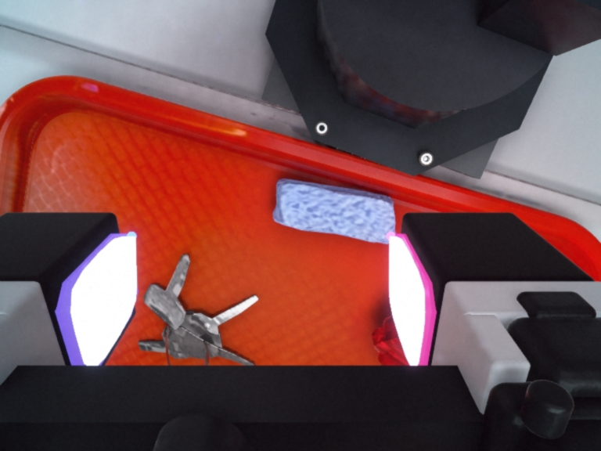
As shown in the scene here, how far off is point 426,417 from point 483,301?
0.064 feet

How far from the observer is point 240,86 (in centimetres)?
25.0

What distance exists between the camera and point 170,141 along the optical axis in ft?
0.849

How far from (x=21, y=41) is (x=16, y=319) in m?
0.276

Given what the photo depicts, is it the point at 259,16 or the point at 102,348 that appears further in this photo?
the point at 259,16

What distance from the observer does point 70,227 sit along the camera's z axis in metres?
0.085

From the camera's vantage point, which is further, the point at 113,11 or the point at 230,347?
the point at 230,347

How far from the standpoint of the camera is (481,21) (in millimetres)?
154

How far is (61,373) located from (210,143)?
0.212 meters

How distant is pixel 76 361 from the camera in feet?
0.247

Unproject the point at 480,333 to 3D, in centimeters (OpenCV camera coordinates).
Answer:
(2.4, 1.4, 5.5)

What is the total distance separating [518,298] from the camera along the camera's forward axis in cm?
6.1

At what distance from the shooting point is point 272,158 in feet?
0.829

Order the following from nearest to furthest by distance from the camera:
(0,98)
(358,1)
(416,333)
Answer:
1. (416,333)
2. (358,1)
3. (0,98)

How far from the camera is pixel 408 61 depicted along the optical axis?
16.5cm

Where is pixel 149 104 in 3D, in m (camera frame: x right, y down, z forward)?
(-0.088, -0.071, 0.238)

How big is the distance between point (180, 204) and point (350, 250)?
11.6 cm

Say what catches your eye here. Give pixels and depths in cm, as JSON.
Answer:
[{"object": "silver metallic trinket", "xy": [199, 335], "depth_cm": 27.9}, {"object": "blue sponge", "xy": [304, 201], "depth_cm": 24.0}]
